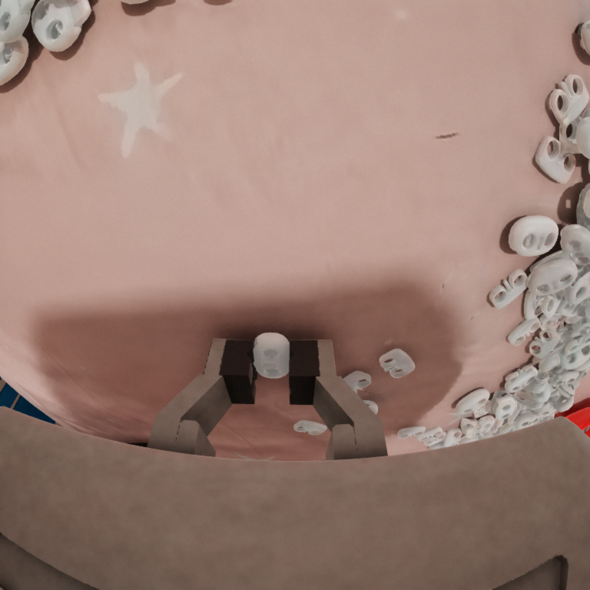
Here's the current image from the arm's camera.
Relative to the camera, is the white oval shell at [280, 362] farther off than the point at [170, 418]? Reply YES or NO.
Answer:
YES
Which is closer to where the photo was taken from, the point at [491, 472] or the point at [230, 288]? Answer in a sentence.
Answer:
Of the point at [491, 472] and the point at [230, 288], the camera is closer to the point at [491, 472].
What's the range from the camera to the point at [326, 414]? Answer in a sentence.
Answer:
Measured from the camera, the point at [326, 414] is 8.8 cm away.
